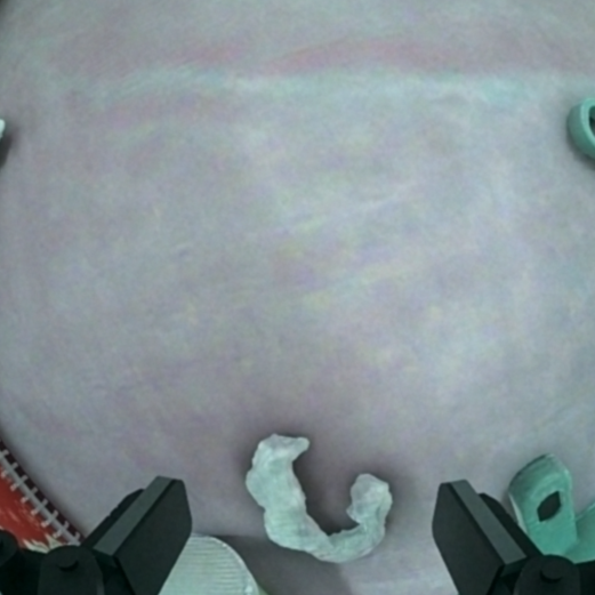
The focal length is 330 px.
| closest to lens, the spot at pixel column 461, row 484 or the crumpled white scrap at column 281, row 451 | the spot at pixel column 461, row 484 |
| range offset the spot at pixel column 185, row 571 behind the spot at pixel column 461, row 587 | 0.05 m |
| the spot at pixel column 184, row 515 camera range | 0.08 m |
